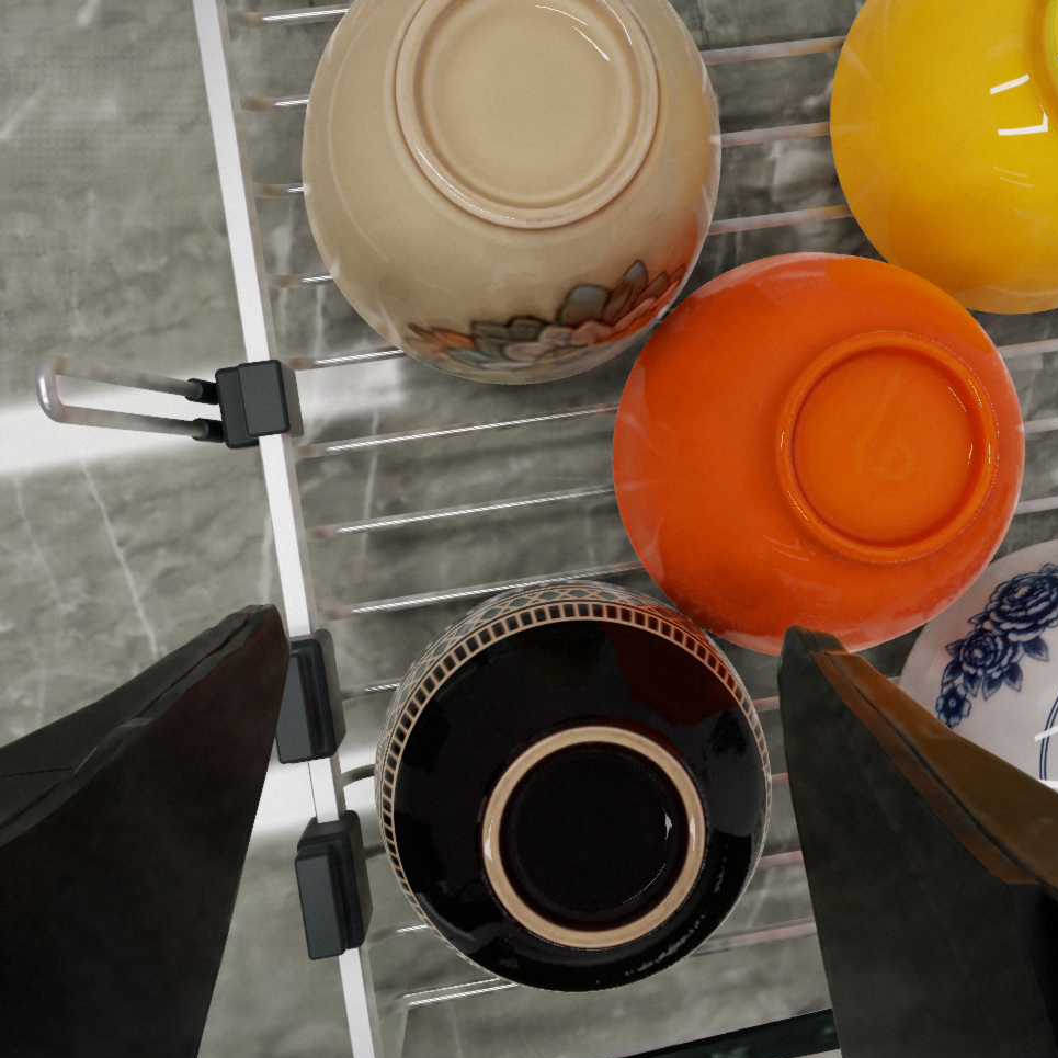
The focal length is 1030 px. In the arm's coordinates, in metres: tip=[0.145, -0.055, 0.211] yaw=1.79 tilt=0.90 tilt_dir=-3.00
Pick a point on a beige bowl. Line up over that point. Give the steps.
Beige bowl: at (508, 128)
Where the gripper would land: (485, 541)
Gap right in the picture: about 0.001 m
Gap up in the picture: about 0.097 m
Picture right, in the arm's axes = (cos(yaw), sin(yaw)) = (cos(1.79), sin(1.79)) = (-0.217, 0.976)
Picture up, in the arm's axes = (-sin(yaw), cos(yaw)) = (-0.976, -0.217)
Move = gap right * picture right + gap up * picture up = 0.001 * (-0.217, 0.976) + 0.097 * (-0.976, -0.217) = (-0.095, -0.020) m
Target = tip + move = (0.145, -0.055) + (-0.095, -0.020) = (0.050, -0.075) m
Length of the move = sqrt((-0.095)^2 + (-0.020)^2) = 0.097 m
Already lined up (within 0.02 m)? 0.097 >= 0.02, so no
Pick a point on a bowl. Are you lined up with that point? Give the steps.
Bowl: at (776, 374)
Where the gripper would land: (485, 541)
Gap right in the picture: about 0.067 m
Gap up in the picture: about 0.045 m
Picture right, in the arm's axes = (cos(yaw), sin(yaw)) = (cos(1.79), sin(1.79)) = (-0.217, 0.976)
Picture up, in the arm's axes = (-sin(yaw), cos(yaw)) = (-0.976, -0.217)
Move = gap right * picture right + gap up * picture up = 0.067 * (-0.217, 0.976) + 0.045 * (-0.976, -0.217) = (-0.058, 0.056) m
Target = tip + move = (0.145, -0.055) + (-0.058, 0.056) = (0.087, 0.001) m
Length of the move = sqrt((-0.058)^2 + 0.056^2) = 0.081 m
Lined up (within 0.02 m)? 0.081 >= 0.02, so no
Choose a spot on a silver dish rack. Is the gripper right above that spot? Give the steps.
Silver dish rack: at (245, 422)
Where the gripper would land: (485, 541)
Gap right in the picture: about -0.063 m
Gap up in the picture: about 0.033 m
Picture right, in the arm's axes = (cos(yaw), sin(yaw)) = (cos(1.79), sin(1.79)) = (-0.217, 0.976)
Picture up, in the arm's axes = (-sin(yaw), cos(yaw)) = (-0.976, -0.217)
Move = gap right * picture right + gap up * picture up = -0.063 * (-0.217, 0.976) + 0.033 * (-0.976, -0.217) = (-0.019, -0.069) m
Target = tip + move = (0.145, -0.055) + (-0.019, -0.069) = (0.126, -0.124) m
Length of the move = sqrt((-0.019)^2 + (-0.069)^2) = 0.072 m
Lined up (within 0.02 m)? 0.072 >= 0.02, so no
